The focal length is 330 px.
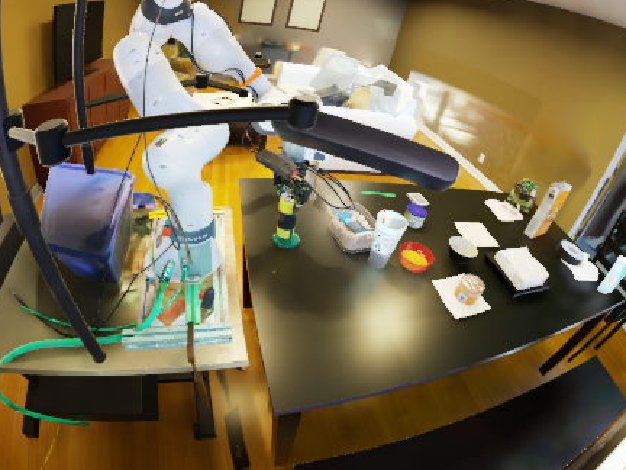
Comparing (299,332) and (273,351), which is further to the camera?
(299,332)

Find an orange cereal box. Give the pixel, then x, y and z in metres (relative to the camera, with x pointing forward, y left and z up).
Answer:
[542,218], at (1.284, -1.085, 0.091)

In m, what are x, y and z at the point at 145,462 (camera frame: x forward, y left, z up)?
(0.999, 0.728, -0.897)

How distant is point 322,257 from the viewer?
1.026 meters

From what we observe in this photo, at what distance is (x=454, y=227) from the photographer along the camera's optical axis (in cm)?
130.4

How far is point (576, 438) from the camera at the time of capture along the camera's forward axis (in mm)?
800

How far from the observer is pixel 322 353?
29.64 inches

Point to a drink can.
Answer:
[286,228]

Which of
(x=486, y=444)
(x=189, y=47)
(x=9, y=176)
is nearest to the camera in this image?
(x=9, y=176)

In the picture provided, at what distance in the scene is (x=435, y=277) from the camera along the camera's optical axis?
1.028 metres

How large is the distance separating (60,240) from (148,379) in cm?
72.2

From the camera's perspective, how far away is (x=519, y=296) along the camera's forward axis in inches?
39.71

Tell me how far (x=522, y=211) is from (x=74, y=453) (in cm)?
255.9

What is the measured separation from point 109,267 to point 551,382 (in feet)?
5.391

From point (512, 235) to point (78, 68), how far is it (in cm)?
180.8

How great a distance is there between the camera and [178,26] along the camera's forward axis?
0.606 meters

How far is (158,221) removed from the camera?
101.1 cm

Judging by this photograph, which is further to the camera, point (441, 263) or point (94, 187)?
point (441, 263)

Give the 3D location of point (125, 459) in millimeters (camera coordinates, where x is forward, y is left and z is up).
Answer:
(983, 821, -892)
